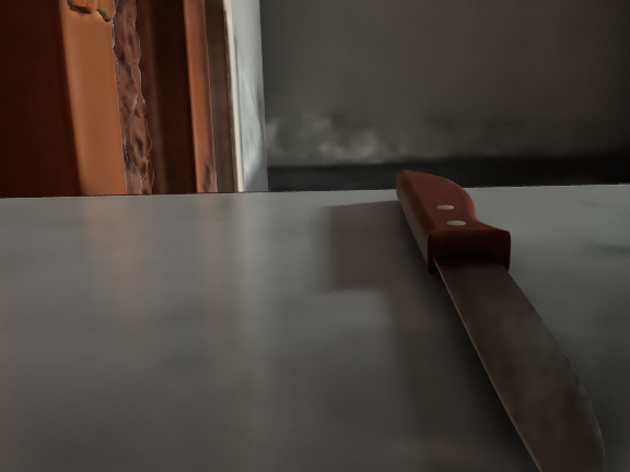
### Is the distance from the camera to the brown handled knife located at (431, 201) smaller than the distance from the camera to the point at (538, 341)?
no

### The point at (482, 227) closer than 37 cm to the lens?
yes

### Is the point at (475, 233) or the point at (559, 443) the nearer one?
The nearer one is the point at (559, 443).

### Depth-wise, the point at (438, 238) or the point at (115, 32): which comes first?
The point at (438, 238) is nearer the lens.

